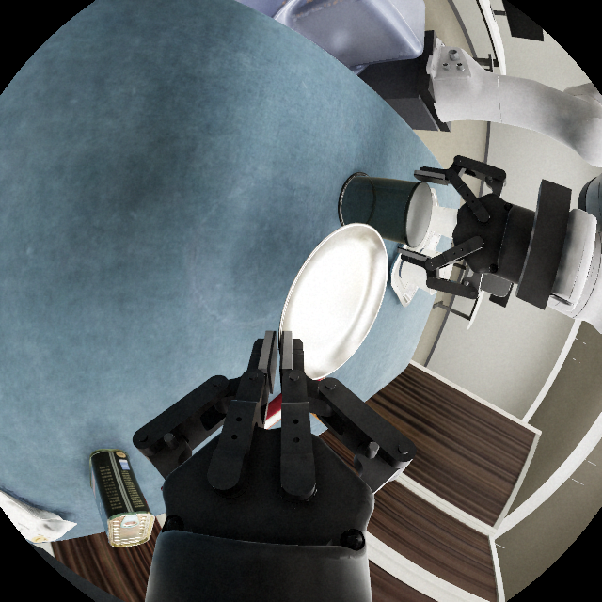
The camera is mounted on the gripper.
please estimate depth for the dark cylindrical container at pixel 411,205
1) 45.9 cm
2) 86.9 cm
3) 24.3 cm
3
Distance of the silver saucer at pixel 341,267 relative to the dark cylindrical container at pixel 411,205?
1) 29.7 cm
2) 12.3 cm
3) 7.9 cm
4) 19.1 cm
2
Measure the surface at 458,493 to the surface at 234,404, straight line.
1) 176.2 cm
2) 74.8 cm
3) 114.8 cm
3
What's the as-the-crow-flies distance from the surface at 258,408 to the surface at 330,320?
1) 8.8 cm
2) 12.7 cm
3) 6.0 cm
2
How far back from the lens is the silver saucer at pixel 341,267?
1) 44.1 cm
2) 20.3 cm
3) 4.3 cm
4) 9.3 cm
2
am i right that the surface at 359,324 is further from camera than the surface at 325,290
1) No
2) Yes
2
The surface at 234,404 vs the surface at 330,320: is the first one farther from the camera?
1) Yes
2) No
2
